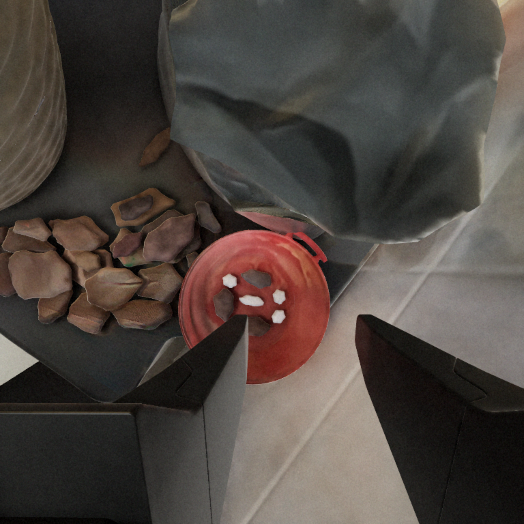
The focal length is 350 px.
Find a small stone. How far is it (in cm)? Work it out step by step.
Location: (261, 282)
Opposite edges: (240, 274), (271, 282)
Size in pixels = √((271 - 240)² + (282 - 274)²) = 32 px
True size ≈ 3.2 cm
Depth = focal length · true size / size in pixels = 350 · 3.2 / 32 = 35.0 cm
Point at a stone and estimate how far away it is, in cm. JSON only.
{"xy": [226, 305], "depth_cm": 33.7}
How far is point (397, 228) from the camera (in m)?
0.193
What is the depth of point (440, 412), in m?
0.064
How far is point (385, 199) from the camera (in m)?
0.180
